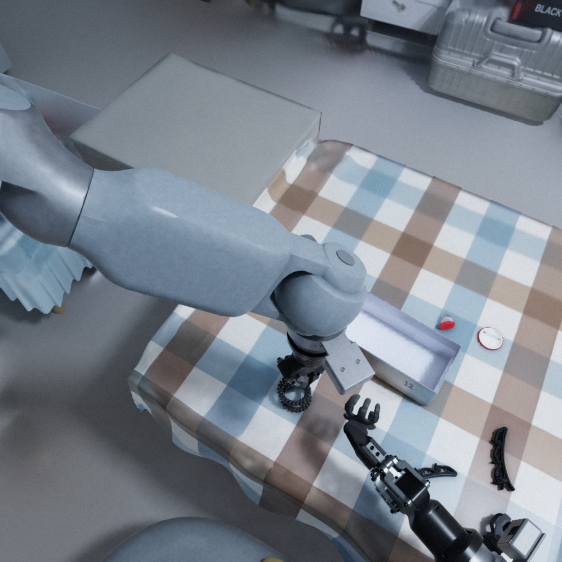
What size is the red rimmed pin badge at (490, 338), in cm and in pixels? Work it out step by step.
Actual span ≈ 4.4 cm
Endpoints: (481, 329), (499, 348)
Span in pixels = √((499 - 481)² + (348 - 329)²) = 26 px
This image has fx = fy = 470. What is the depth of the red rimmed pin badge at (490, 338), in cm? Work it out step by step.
Distance from the camera = focal length × actual span / span in pixels = 470 × 4.4 / 26 = 79.5 cm
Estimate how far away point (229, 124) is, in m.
1.043
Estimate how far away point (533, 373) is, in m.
0.799
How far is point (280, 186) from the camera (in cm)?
100.5
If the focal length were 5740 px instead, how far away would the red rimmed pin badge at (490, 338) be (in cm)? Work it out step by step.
Distance from the camera = focal length × actual span / span in pixels = 5740 × 4.4 / 26 = 971.4 cm
